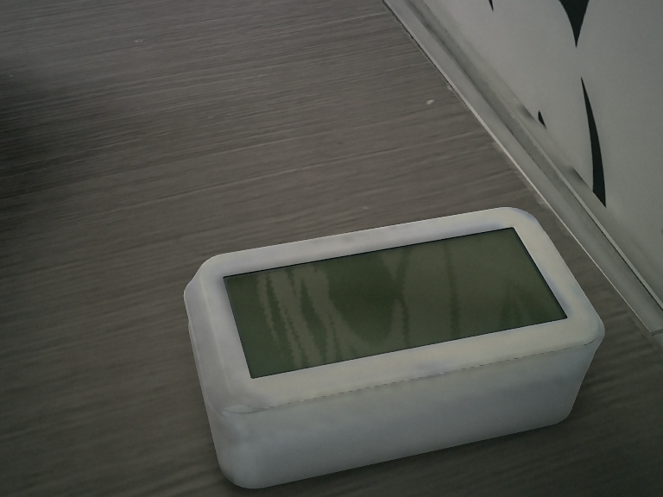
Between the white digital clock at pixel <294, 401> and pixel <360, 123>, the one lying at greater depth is pixel <360, 123>.
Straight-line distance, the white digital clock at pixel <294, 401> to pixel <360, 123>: 8.6 inches.
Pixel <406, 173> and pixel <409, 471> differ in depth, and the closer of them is pixel <409, 471>.
